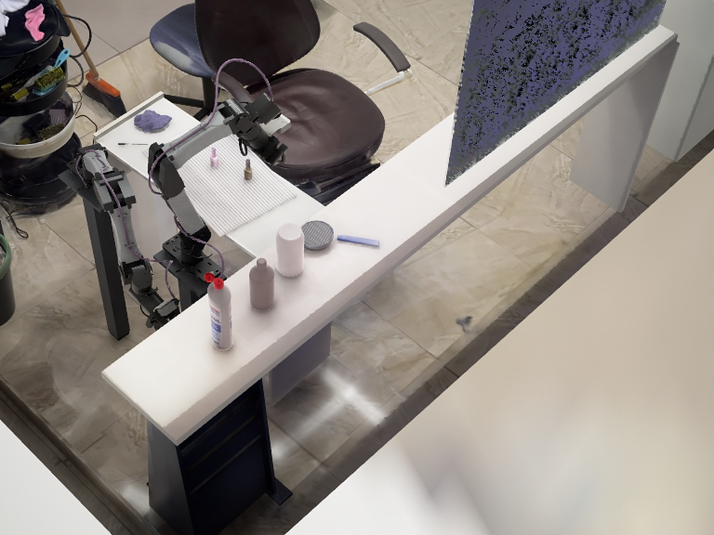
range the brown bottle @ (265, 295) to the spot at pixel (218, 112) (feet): 1.6
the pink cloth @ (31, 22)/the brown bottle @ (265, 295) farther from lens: pink cloth
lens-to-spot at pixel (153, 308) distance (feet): 10.5
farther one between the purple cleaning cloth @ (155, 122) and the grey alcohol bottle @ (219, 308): purple cleaning cloth
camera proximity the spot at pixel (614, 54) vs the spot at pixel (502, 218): spot at pixel (614, 54)
